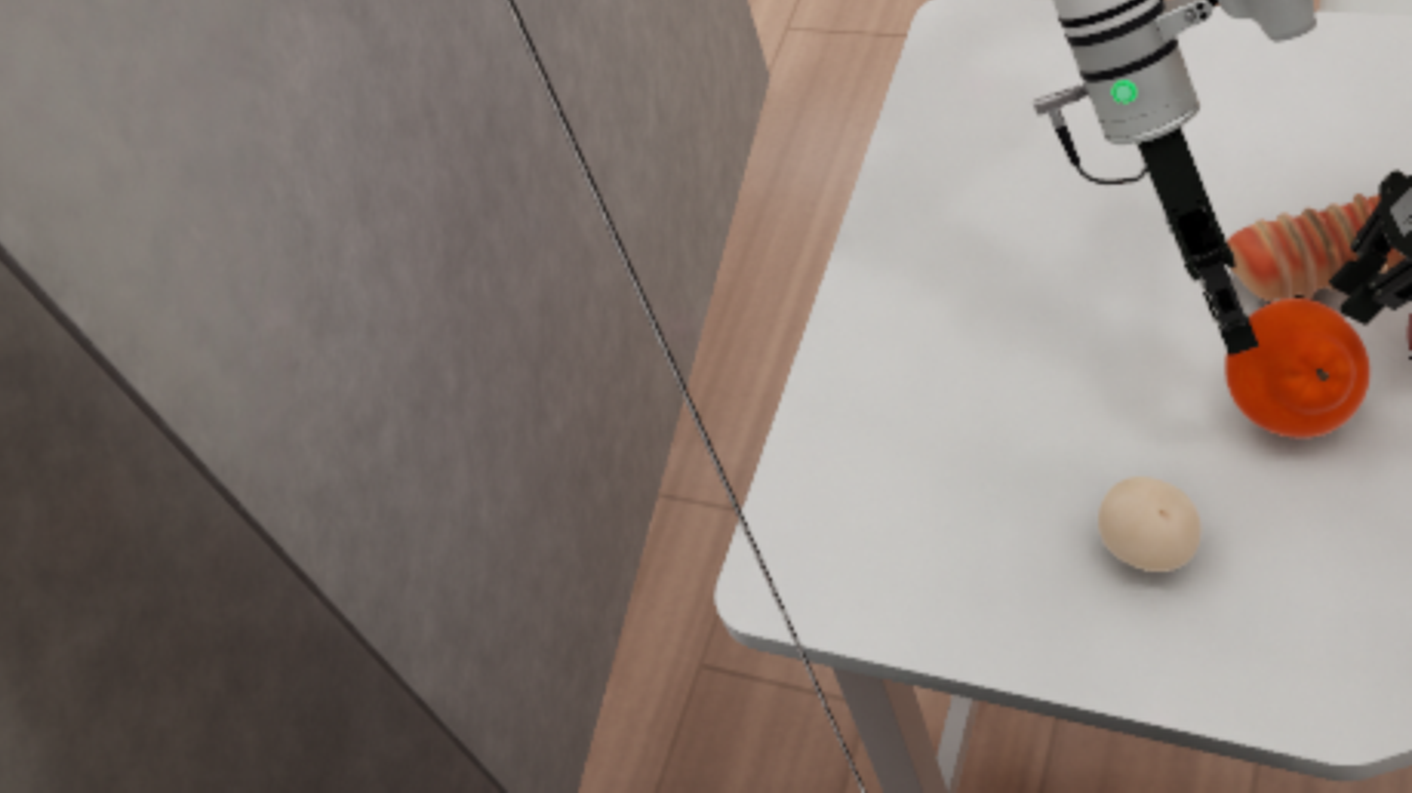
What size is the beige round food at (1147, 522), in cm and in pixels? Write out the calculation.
True size: about 6.0 cm
Edge pixels: (1104, 501), (1196, 547)
Size in pixels = sqrt((1196 - 1104)^2 + (547 - 501)^2) = 103 px
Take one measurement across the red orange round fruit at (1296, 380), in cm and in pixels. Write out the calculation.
True size: about 8.6 cm
Edge pixels: (1296, 298), (1296, 435)
Size in pixels = 435 - 298 = 137 px
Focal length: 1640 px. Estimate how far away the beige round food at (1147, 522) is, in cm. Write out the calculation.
Depth = focal length * true size / size in pixels = 1640 * 6.0 / 103 = 95.5 cm
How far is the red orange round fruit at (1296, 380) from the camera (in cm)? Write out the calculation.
Depth = focal length * true size / size in pixels = 1640 * 8.6 / 137 = 102.9 cm
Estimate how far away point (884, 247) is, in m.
1.240
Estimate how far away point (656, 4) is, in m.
1.960
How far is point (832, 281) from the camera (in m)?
1.235
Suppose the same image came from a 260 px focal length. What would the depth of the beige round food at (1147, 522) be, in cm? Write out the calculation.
Depth = focal length * true size / size in pixels = 260 * 6.0 / 103 = 15.1 cm
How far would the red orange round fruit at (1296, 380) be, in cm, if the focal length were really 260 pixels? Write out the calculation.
Depth = focal length * true size / size in pixels = 260 * 8.6 / 137 = 16.3 cm
